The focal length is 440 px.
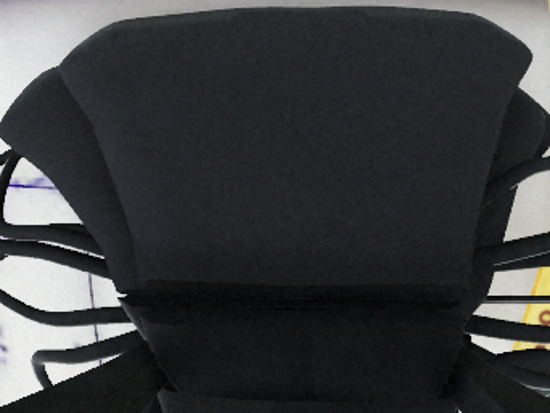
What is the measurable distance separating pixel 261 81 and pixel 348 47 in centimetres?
3.1

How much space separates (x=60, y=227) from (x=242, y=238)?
0.210 feet

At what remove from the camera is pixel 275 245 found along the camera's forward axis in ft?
0.274

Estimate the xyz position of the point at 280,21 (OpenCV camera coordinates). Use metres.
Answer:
(0.001, -0.062, 0.140)

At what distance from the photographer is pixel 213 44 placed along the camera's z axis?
13.1 centimetres

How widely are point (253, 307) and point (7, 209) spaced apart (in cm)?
19.1

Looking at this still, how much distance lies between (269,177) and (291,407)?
0.049 metres

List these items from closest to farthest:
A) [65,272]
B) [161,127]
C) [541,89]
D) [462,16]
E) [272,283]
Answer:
[272,283] < [161,127] < [462,16] < [541,89] < [65,272]

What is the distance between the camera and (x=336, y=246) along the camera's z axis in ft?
0.270

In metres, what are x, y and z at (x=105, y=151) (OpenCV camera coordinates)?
(-0.043, -0.014, 0.104)

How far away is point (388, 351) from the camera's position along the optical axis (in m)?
0.078

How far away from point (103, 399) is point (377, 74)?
0.101 meters

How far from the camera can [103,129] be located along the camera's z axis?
0.354ft

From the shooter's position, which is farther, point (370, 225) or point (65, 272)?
point (65, 272)

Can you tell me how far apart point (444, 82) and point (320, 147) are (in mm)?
43

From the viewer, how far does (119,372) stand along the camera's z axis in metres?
0.074

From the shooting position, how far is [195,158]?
98mm

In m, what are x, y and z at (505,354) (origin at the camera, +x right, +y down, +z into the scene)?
(0.059, 0.038, 0.097)

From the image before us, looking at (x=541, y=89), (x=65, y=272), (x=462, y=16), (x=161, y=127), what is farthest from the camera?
(x=65, y=272)

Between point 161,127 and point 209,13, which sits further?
point 209,13

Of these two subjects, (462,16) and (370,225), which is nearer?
(370,225)

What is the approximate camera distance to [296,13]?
144 mm

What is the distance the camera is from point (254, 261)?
0.082 meters
